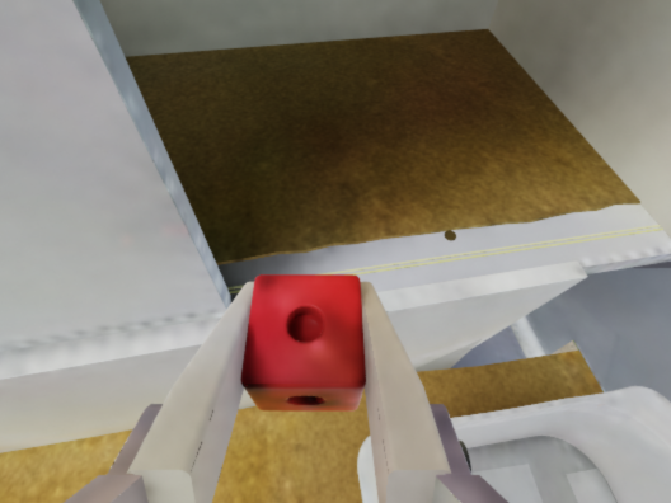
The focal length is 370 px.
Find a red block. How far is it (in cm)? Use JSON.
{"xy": [317, 372], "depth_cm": 9.9}
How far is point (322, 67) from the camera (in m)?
0.418
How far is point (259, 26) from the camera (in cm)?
42.7
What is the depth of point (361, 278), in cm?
25.9
